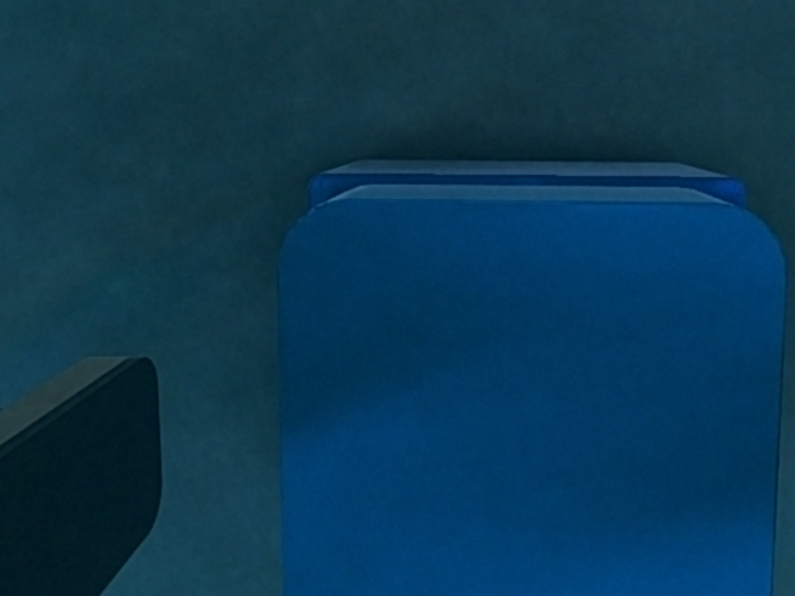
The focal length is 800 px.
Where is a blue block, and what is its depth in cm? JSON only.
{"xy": [509, 409], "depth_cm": 9.7}
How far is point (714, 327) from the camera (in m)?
0.095
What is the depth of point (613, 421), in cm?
9.7
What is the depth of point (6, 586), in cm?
6.9
